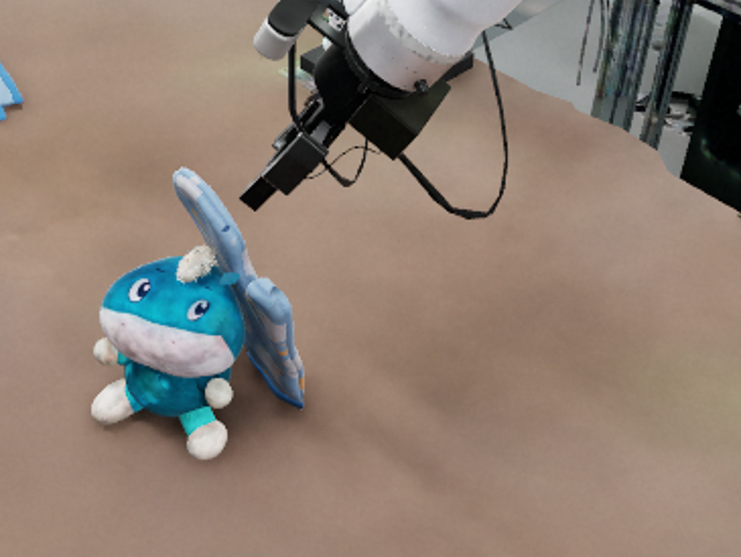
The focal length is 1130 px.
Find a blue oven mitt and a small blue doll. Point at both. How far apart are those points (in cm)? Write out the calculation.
Blue oven mitt: pixel (201, 200), depth ≈ 103.6 cm
Small blue doll: pixel (195, 342), depth ≈ 103.1 cm
Offset across the image ≈ 13.0 cm
Depth offset = 103.6 − 103.1 = 0.5 cm
Total distance = √(offset across the image² + depth offset²) = √(13.0² + 0.5²) = 13.0 cm
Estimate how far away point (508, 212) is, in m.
1.458
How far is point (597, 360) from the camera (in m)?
1.260
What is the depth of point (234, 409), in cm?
116.0
